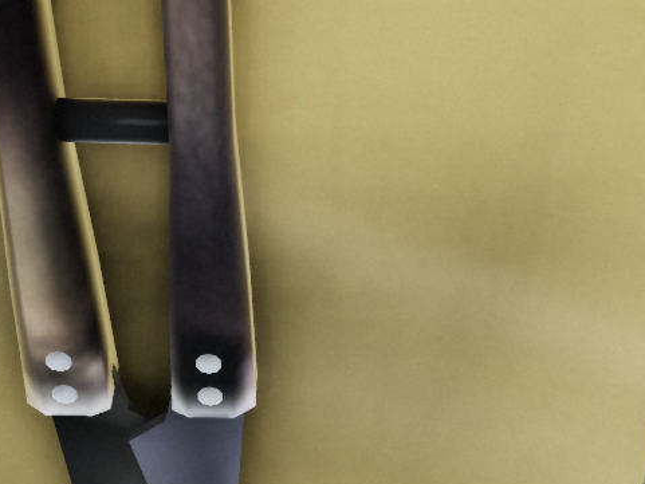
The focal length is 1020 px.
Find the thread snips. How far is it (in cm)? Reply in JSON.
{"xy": [193, 124], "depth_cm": 8.4}
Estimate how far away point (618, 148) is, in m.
0.097
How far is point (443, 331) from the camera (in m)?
0.112
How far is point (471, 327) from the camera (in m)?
0.111
